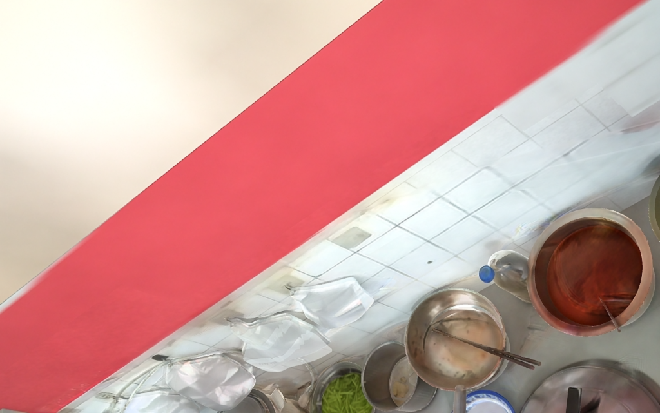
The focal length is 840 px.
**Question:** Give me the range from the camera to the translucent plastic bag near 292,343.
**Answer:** 1.85 m

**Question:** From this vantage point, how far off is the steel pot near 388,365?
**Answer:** 2.05 m

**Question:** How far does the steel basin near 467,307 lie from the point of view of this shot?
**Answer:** 1.89 m

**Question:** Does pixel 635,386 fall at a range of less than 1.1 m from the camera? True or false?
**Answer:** false

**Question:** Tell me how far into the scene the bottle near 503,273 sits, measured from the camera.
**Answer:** 1.75 m

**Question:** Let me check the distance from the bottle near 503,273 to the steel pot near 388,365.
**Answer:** 0.45 m

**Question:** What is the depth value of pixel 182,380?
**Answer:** 1.95 m

